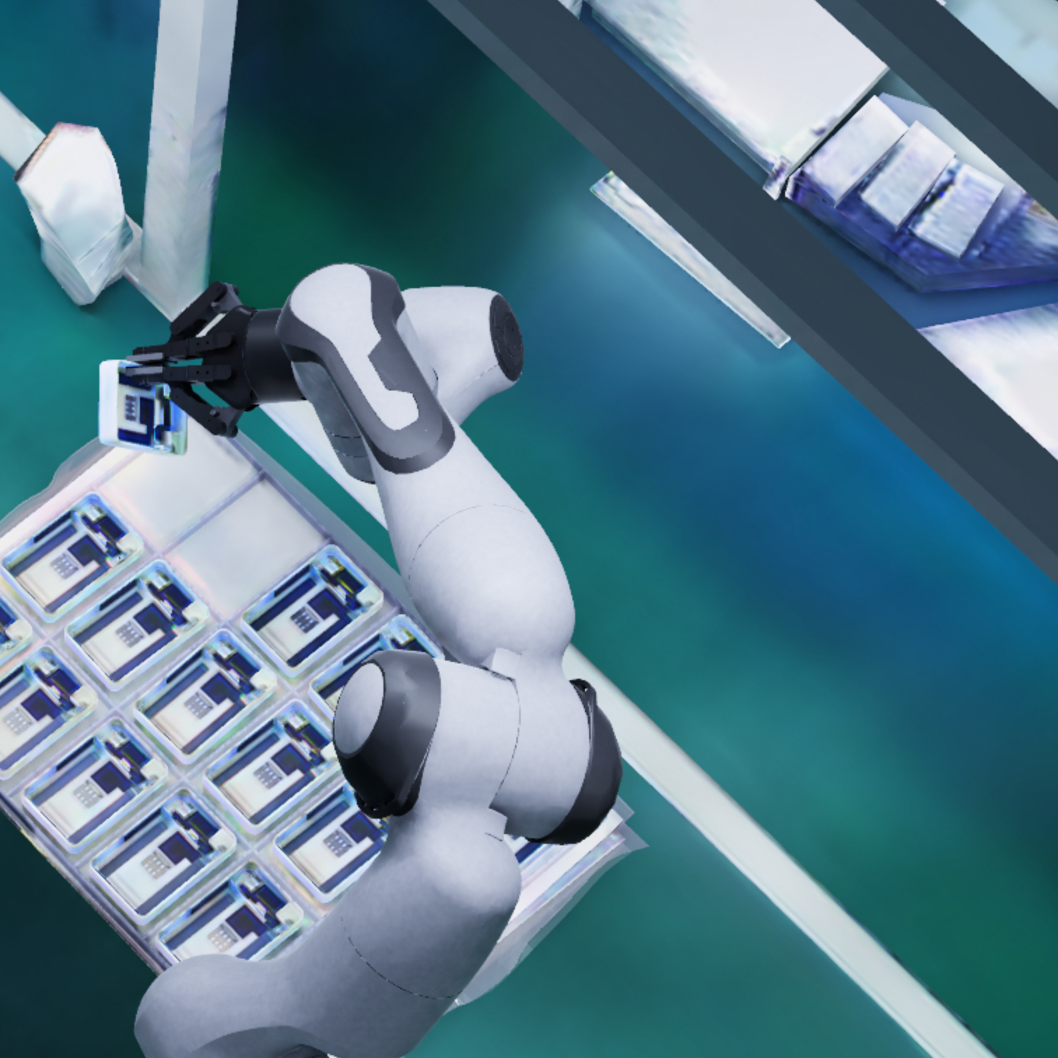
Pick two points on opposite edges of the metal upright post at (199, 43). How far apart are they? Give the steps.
Physical size ≈ 6.0 cm
Opposite edges: (158, 40), (233, 47)
Size in pixels = √((233 - 158)² + (47 - 40)²) = 75 px
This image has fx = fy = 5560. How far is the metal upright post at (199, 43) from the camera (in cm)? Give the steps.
Distance from the camera = focal length × physical size / size in pixels = 5560 × 6.0 / 75 = 444.8 cm
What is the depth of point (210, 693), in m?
4.608
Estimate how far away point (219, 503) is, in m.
4.693
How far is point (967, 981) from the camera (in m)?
4.605
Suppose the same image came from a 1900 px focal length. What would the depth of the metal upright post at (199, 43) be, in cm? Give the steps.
Distance from the camera = focal length × physical size / size in pixels = 1900 × 6.0 / 75 = 152.0 cm
